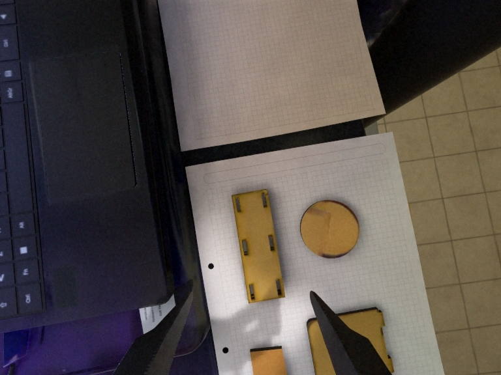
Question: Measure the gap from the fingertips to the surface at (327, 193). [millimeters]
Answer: 112 millimeters

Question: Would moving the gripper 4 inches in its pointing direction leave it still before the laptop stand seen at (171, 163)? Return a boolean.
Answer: false

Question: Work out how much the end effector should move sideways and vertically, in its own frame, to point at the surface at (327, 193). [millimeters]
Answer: right: 77 millimeters, up: 57 millimeters

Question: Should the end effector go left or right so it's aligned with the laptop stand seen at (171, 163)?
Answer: left

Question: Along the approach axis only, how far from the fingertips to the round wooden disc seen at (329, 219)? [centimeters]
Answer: 4.8 centimeters

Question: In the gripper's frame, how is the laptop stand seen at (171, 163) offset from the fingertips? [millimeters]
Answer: left: 74 millimeters, up: 87 millimeters, forward: 52 millimeters

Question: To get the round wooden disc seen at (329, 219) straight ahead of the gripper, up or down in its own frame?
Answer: up

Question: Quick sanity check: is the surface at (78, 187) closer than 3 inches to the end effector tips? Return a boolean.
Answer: false

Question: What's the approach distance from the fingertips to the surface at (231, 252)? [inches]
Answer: 1.8 inches

